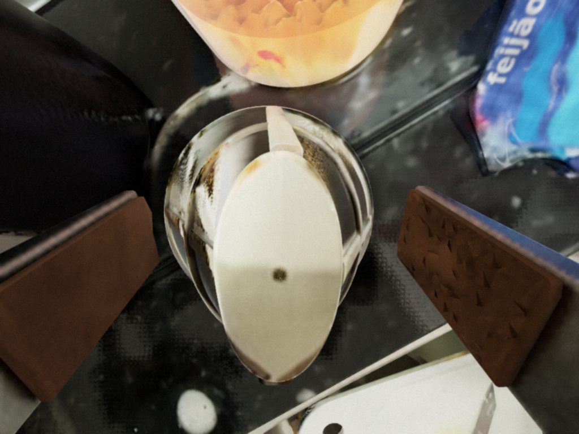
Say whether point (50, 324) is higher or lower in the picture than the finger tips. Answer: lower
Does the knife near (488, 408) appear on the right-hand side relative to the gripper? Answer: yes
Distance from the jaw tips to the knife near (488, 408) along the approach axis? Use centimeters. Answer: 7.4 cm
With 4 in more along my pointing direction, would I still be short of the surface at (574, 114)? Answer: no
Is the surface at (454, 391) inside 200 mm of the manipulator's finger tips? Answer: no
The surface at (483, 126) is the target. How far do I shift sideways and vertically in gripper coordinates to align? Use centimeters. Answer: right by 12.8 cm and up by 2.5 cm
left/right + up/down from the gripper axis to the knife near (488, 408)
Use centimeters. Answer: right by 20.8 cm and down by 24.4 cm
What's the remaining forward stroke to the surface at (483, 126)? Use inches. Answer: 3.4 in
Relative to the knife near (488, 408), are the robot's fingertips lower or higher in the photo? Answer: higher
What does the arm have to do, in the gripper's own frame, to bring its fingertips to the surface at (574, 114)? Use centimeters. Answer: right by 17.2 cm, up by 3.3 cm and forward by 7.8 cm
